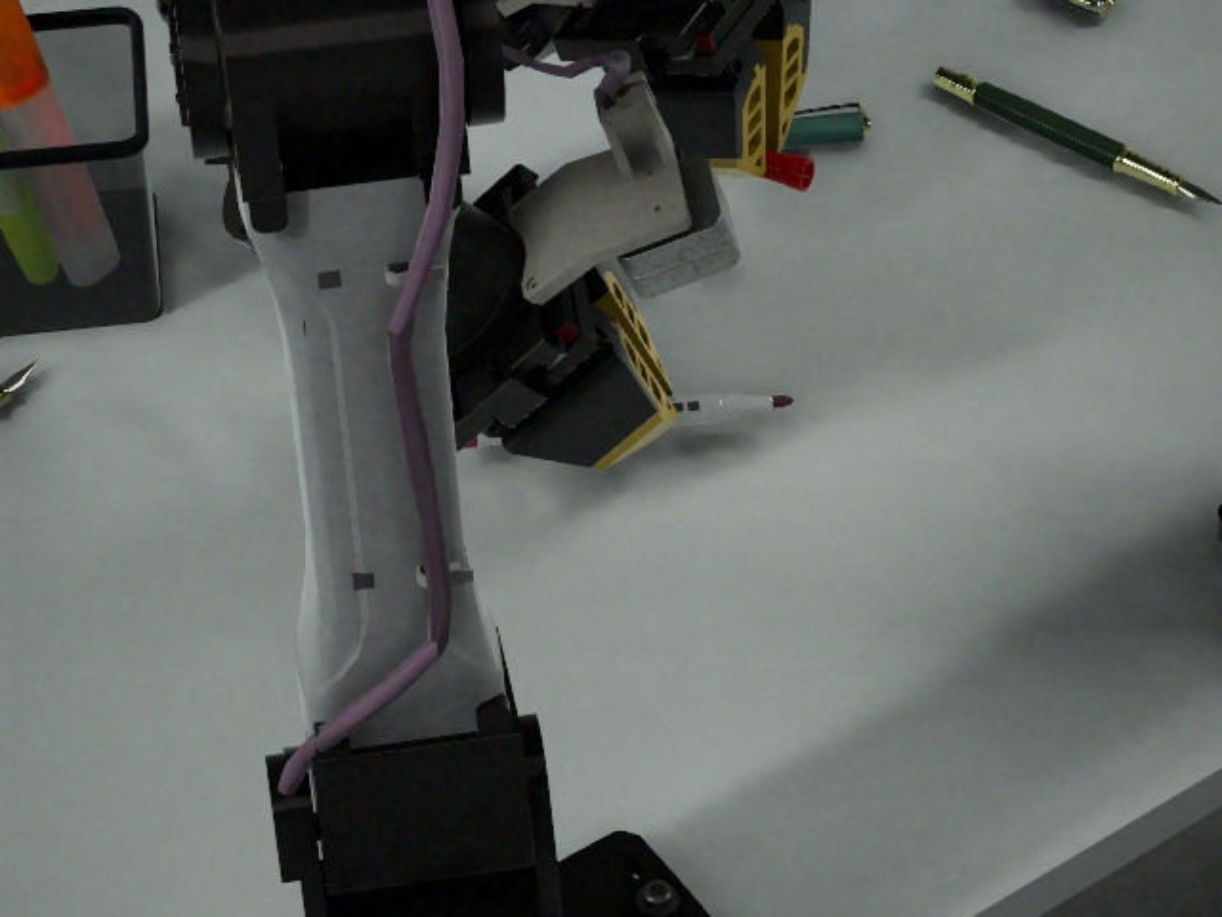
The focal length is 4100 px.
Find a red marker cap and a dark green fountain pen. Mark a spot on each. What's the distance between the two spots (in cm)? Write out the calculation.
Red marker cap: pixel (789, 169), depth ≈ 163.4 cm
Dark green fountain pen: pixel (976, 92), depth ≈ 171.3 cm
Offset across the image ≈ 9.0 cm
Depth offset = 171.3 − 163.4 = 7.9 cm
Total distance = √(offset across the image² + depth offset²) = √(9.0² + 7.9²) = 12.0 cm
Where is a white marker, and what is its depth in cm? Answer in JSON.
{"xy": [724, 404], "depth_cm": 157.8}
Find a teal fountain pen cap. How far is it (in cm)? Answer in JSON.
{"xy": [852, 127], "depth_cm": 169.9}
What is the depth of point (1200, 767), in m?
1.476
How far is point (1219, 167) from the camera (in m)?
1.692
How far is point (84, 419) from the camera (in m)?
1.608
